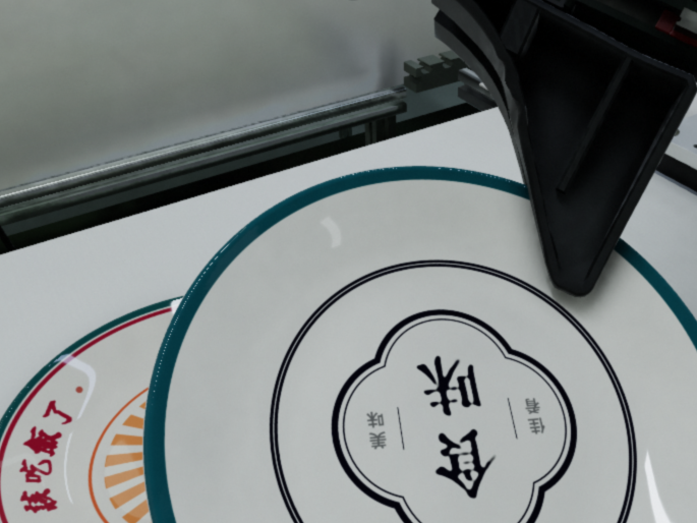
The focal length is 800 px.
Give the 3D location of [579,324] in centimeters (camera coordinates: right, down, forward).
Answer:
(8.0, 2.2, 27.7)

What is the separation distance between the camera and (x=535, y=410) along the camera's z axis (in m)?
0.26

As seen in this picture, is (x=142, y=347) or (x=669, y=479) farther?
(x=142, y=347)

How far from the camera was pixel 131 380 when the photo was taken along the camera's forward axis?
458 mm

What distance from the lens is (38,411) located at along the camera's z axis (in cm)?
42.7

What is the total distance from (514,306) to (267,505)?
106 millimetres

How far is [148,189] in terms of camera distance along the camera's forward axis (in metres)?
2.18

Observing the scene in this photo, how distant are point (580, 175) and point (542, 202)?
1.8 cm

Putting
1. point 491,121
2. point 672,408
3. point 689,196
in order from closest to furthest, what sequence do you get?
point 672,408 < point 689,196 < point 491,121

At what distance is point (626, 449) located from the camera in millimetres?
257

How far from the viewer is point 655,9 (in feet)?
0.86

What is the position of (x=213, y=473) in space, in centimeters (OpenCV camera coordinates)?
(-3.8, 5.9, 23.4)

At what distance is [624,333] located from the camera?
0.897 feet

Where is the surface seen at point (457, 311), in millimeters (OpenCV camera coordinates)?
(38, 17, 276)

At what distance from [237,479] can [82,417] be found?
0.23 m

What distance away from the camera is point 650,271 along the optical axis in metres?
0.28

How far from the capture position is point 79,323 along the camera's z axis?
1.684ft

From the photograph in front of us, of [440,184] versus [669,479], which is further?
[440,184]

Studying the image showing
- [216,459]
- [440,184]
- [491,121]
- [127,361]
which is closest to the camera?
[216,459]

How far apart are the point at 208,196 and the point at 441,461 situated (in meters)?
0.42

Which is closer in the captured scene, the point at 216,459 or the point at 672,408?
the point at 216,459

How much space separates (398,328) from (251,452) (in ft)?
0.20

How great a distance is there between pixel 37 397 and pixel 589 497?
29.7 centimetres
